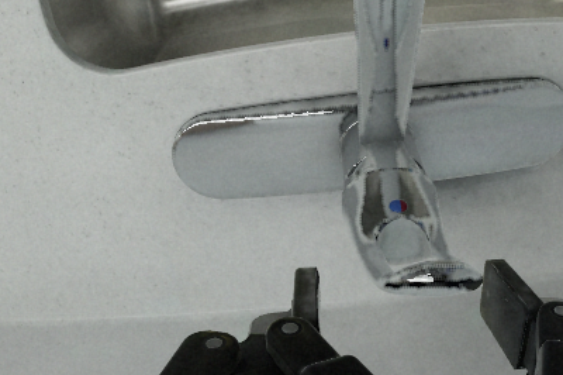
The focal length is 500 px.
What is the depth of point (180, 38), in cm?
37.6
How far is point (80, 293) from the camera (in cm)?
38.2
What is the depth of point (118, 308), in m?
0.39
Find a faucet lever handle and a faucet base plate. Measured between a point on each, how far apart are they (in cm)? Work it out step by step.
Faucet lever handle: pixel (404, 205), depth ≈ 20.5 cm
Faucet base plate: pixel (293, 140), depth ≈ 28.6 cm
Gap across the image ≈ 6.1 cm
Depth gap = 28.6 − 20.5 = 8.1 cm
Straight-line distance = √(gap across the image² + depth gap²) = √(6.1² + 8.1²) = 10.1 cm
